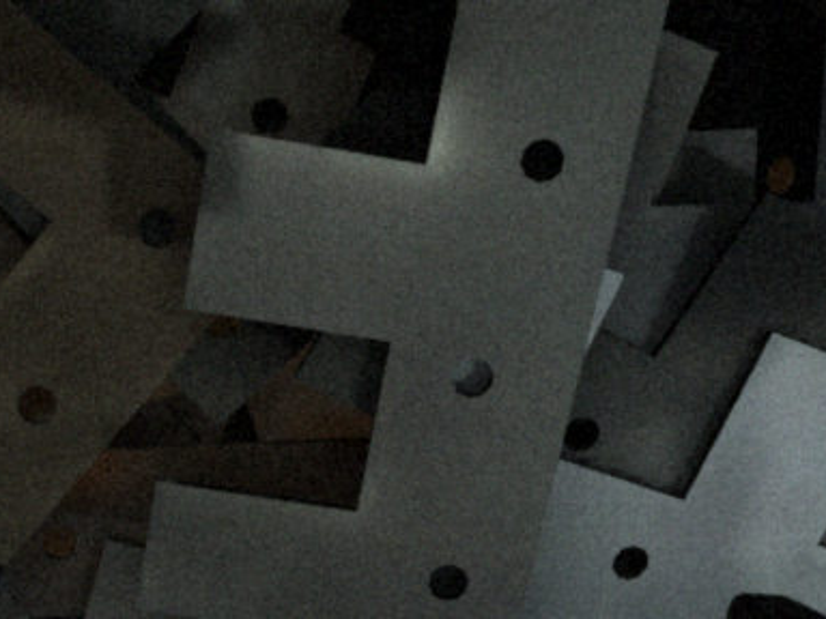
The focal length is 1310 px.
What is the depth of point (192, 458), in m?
0.18
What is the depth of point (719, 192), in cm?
17.3
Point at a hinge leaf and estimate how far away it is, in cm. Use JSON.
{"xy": [293, 246], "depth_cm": 15.4}
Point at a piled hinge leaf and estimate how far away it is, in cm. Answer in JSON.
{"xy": [633, 439], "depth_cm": 17.2}
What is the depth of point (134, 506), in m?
0.18
